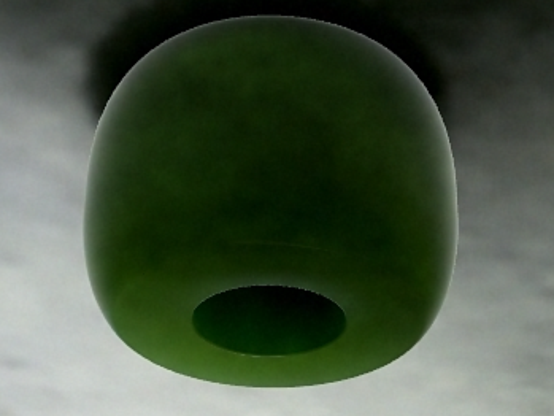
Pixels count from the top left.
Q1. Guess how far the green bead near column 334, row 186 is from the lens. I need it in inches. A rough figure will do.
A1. 4 in.

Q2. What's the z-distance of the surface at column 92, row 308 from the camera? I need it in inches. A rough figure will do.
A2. 6 in.

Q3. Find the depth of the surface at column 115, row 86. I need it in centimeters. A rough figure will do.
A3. 12 cm.

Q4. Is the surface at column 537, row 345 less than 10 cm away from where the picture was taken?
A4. No.

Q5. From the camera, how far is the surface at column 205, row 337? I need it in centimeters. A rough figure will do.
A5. 11 cm.

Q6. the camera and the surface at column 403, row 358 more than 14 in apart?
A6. No.

